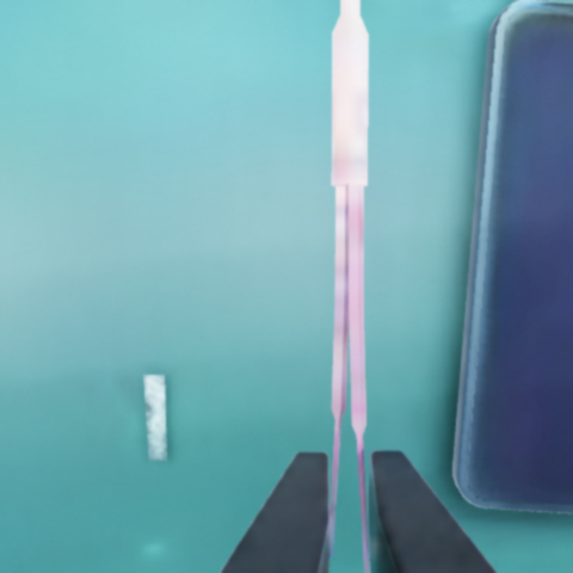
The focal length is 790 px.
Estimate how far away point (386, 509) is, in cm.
8.8
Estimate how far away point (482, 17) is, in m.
0.24
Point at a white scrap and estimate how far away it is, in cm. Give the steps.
Pixel: (155, 425)
Edge pixels: (153, 374), (157, 460)
Apparent size = sqrt((157 - 153)^2 + (460 - 374)^2) = 86 px
Physical size: about 2.7 cm
Depth = focal length * physical size / apparent size = 790 * 2.7 / 86 = 24.8 cm
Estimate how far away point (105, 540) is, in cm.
25.5
